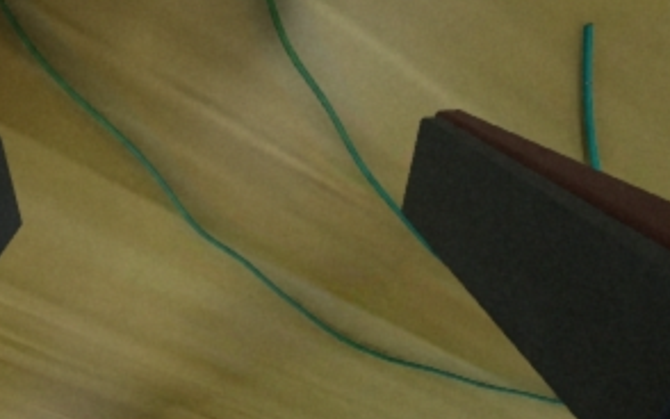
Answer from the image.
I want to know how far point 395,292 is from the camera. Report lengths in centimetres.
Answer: 23.5 centimetres.
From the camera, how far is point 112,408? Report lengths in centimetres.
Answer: 22.4 centimetres.
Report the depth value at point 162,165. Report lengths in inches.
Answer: 7.0 inches.
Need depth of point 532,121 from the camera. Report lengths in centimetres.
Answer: 21.4 centimetres.
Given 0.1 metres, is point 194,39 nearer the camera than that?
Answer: No.
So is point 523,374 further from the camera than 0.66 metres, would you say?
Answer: No.
